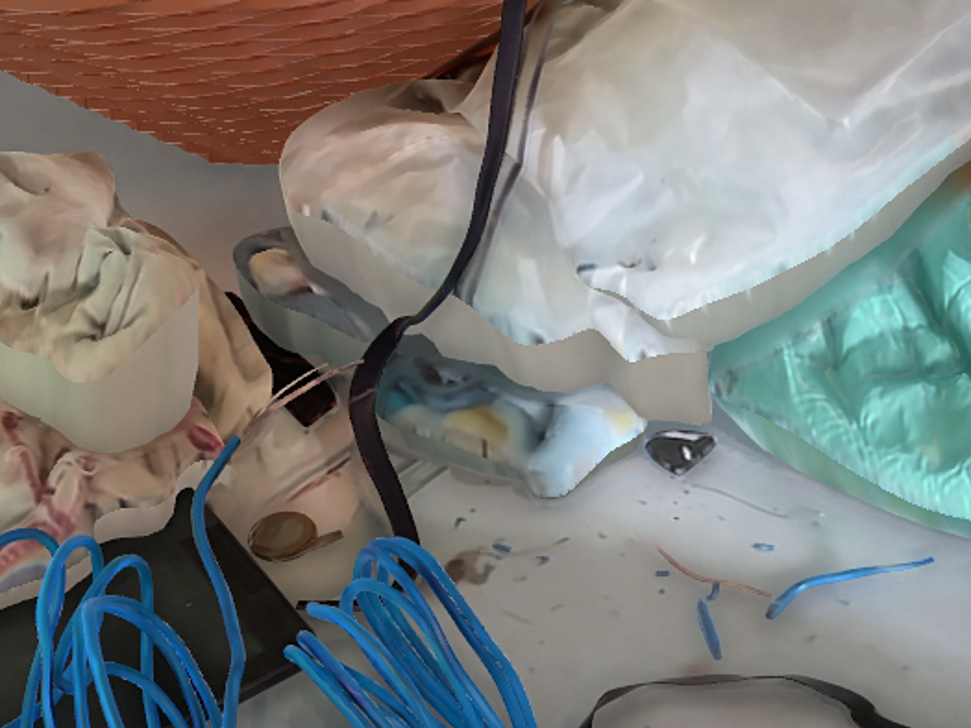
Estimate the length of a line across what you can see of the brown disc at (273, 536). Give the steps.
True size ≈ 2.5 cm
Endpoints: (249, 549), (310, 518)
Size in pixels = √((310 − 249)² + (549 − 518)²) = 68 px
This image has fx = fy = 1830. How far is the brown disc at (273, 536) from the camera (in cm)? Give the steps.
Distance from the camera = focal length × true size / size in pixels = 1830 × 2.5 / 68 = 67.3 cm
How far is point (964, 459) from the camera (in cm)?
61.7
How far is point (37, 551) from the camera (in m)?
0.608
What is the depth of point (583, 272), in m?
0.630
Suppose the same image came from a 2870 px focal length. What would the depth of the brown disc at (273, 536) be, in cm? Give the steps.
Distance from the camera = focal length × true size / size in pixels = 2870 × 2.5 / 68 = 105.5 cm
